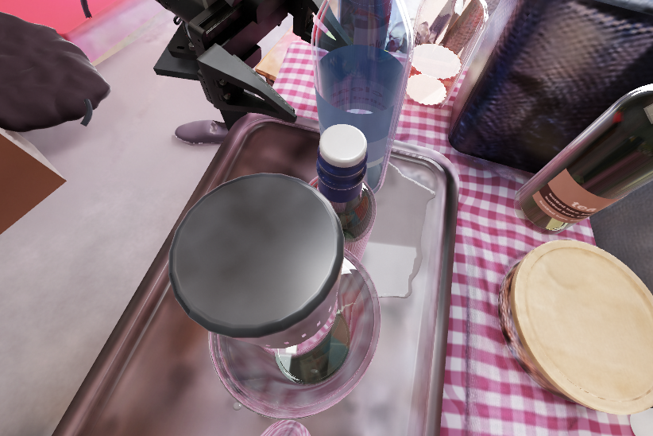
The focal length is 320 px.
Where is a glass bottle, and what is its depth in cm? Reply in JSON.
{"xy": [431, 83], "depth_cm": 43.9}
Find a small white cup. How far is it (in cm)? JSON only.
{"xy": [648, 426], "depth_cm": 28.9}
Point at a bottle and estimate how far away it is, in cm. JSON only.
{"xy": [600, 154], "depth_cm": 28.5}
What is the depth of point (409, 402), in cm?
28.8
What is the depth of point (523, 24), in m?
0.289
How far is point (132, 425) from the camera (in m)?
0.258
